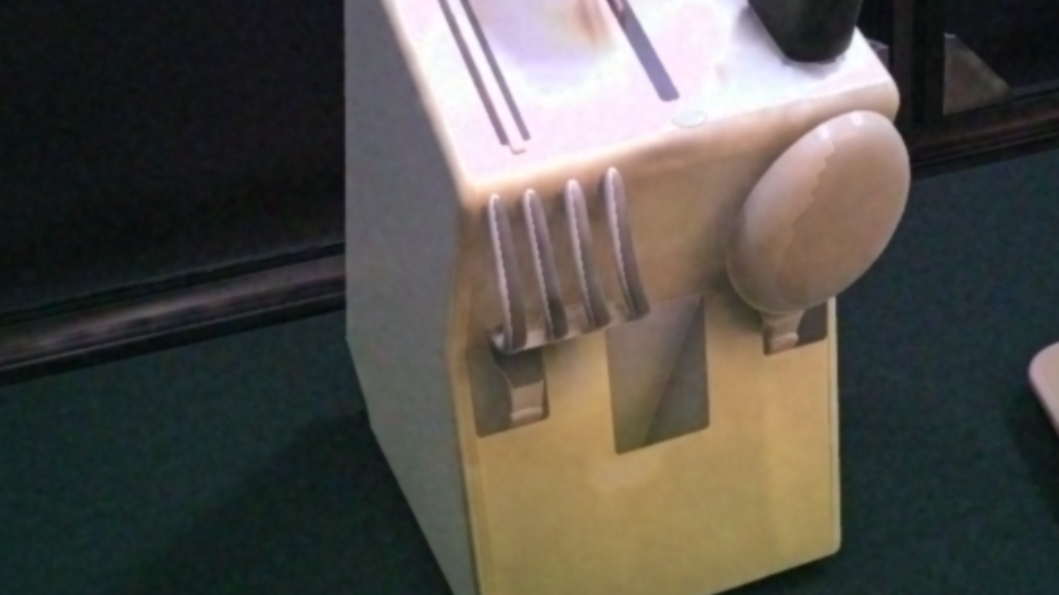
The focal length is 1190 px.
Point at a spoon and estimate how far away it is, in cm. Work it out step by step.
Pixel: (814, 255)
Opposite edges: (742, 298), (899, 132)
Size in the image = sqrt((899 - 742)^2 + (298 - 132)^2) = 228 px
Real size ≈ 3.4 cm
Distance from the camera = focal length * real size / size in the image = 1190 * 3.4 / 228 = 17.7 cm
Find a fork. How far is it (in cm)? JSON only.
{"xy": [522, 341], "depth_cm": 16.3}
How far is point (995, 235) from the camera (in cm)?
36.6
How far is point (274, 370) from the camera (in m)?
0.338
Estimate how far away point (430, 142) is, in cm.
16.9
